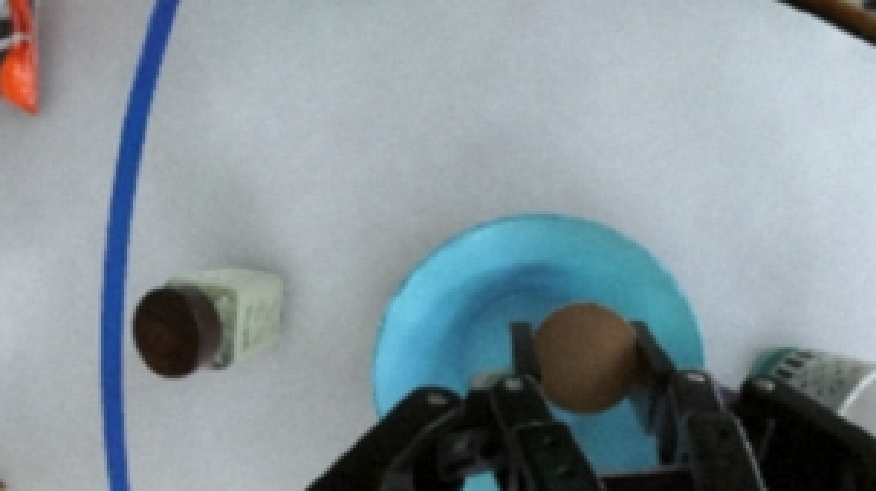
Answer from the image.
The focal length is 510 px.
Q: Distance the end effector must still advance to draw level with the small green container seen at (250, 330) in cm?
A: It's 8.6 centimeters.
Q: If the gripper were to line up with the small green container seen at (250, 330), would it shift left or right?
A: Left, I think.
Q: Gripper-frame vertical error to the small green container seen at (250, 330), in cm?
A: It's 3.4 centimeters down.
